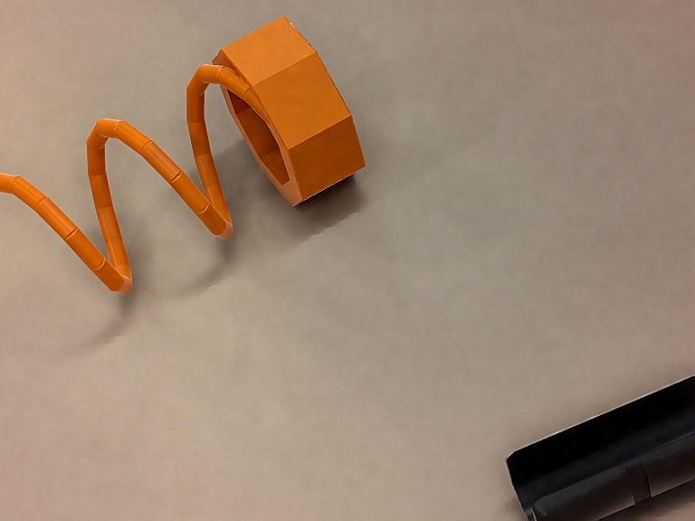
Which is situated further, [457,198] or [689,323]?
[457,198]

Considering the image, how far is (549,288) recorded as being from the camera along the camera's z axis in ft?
1.663

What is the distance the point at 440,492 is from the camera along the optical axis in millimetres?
477

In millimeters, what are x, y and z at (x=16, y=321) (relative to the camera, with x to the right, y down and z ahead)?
(-72, 13, 534)

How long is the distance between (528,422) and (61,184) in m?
0.137

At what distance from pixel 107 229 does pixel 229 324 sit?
1.51 inches

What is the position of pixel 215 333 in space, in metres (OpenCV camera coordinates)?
(-0.028, 0.015, 0.519)

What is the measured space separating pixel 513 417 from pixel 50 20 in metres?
0.182

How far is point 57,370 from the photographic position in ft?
1.711

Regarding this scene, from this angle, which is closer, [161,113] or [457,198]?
[457,198]

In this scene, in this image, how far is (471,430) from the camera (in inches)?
19.13

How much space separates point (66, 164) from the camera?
0.566 m

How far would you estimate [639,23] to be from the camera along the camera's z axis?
556mm

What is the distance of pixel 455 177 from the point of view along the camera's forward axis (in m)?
0.535

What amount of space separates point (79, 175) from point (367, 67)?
7.1cm

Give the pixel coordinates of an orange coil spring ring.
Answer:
[290, 133]

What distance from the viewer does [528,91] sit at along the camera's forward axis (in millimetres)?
549

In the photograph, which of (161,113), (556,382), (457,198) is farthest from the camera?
(161,113)
